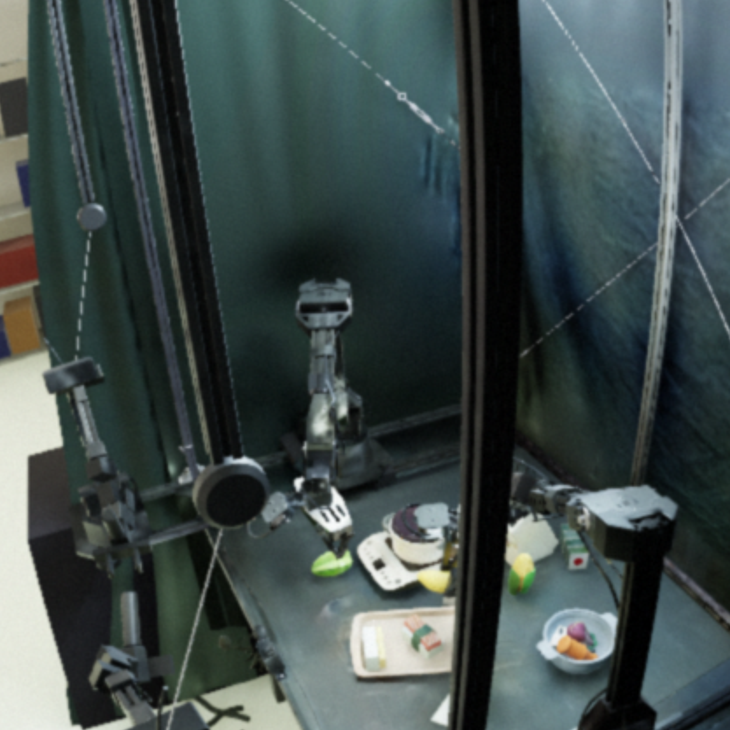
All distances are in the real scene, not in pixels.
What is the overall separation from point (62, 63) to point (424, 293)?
37.55 inches

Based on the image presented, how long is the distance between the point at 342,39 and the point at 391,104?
0.174 m

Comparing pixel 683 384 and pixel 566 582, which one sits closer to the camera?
pixel 683 384

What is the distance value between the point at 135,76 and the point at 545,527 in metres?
1.147

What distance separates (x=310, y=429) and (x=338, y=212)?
1.868ft

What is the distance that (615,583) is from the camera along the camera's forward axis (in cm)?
133.1

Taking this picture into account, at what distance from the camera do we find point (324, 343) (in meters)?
1.353

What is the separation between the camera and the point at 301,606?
52.12 inches

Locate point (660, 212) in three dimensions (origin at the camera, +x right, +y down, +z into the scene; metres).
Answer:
(0.484, -0.257, 1.180)

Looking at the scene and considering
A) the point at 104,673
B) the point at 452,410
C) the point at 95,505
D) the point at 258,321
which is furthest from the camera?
the point at 452,410

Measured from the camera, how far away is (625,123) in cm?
122.2

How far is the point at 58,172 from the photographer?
1.372m

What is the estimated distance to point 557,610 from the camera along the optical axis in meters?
1.281

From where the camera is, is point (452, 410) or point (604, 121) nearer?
point (604, 121)

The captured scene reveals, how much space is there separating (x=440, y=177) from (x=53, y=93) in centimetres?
83.5

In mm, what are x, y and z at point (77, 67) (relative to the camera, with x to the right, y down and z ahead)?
(-526, -580, 1311)

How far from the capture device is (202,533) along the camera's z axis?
1804 millimetres

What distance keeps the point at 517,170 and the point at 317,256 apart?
139.2 centimetres

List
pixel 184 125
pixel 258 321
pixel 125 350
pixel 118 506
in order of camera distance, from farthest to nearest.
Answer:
pixel 258 321
pixel 125 350
pixel 118 506
pixel 184 125

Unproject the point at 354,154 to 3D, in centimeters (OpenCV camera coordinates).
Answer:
(-1.7, -44.4, 157.7)

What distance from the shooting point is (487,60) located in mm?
287

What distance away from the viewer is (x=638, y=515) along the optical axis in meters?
0.757

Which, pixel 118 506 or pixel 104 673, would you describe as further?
pixel 118 506
